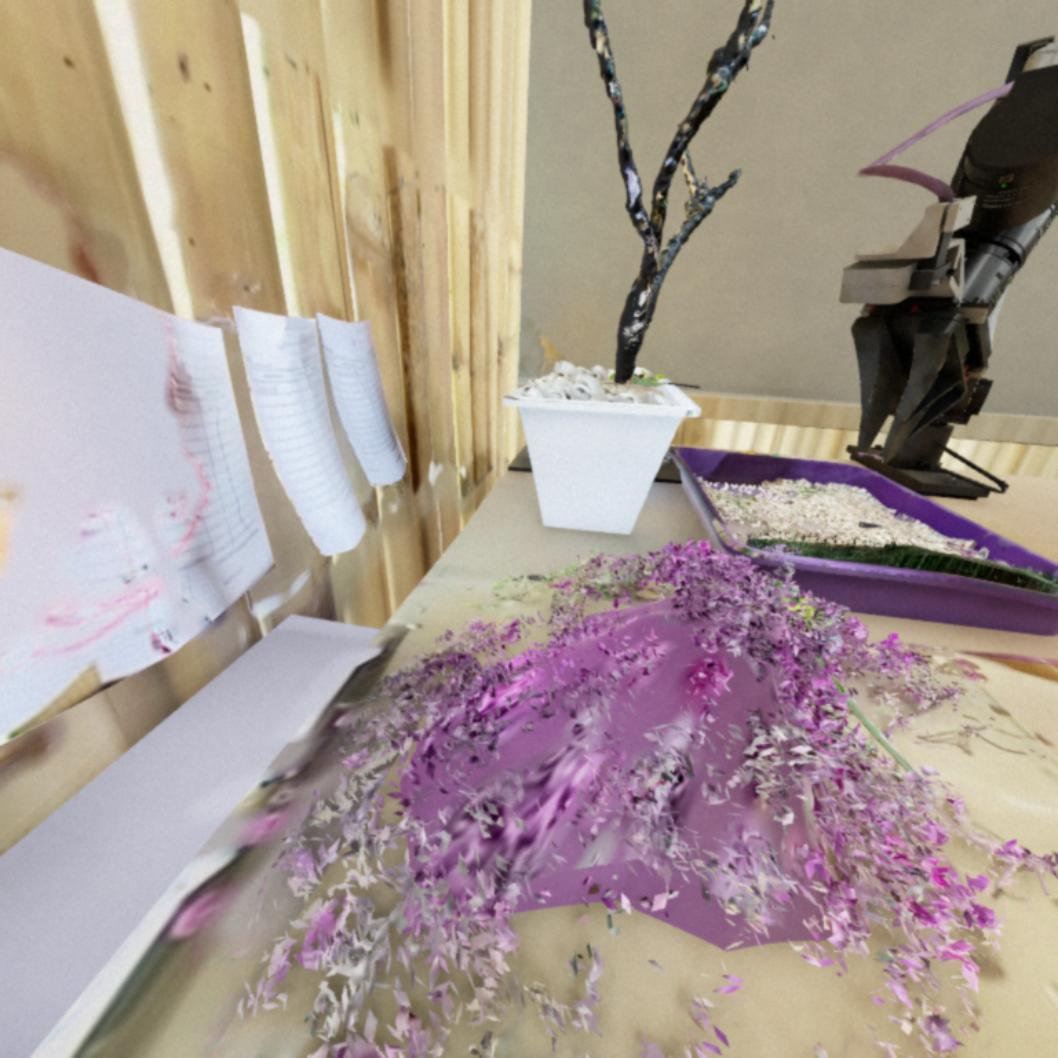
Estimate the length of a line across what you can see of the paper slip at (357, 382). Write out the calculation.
Physical size ≈ 12.6 cm
Edge pixels: (340, 319), (385, 484)
Size in the image = √((385 - 340)² + (484 - 319)²) = 171 px
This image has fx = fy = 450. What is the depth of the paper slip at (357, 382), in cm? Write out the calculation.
Depth = focal length × physical size / size in the image = 450 × 12.6 / 171 = 33.2 cm
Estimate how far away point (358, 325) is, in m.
0.36
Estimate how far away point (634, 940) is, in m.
0.13
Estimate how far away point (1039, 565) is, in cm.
31.7
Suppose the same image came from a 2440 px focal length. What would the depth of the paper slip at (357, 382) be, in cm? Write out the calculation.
Depth = focal length × physical size / size in the image = 2440 × 12.6 / 171 = 179.8 cm
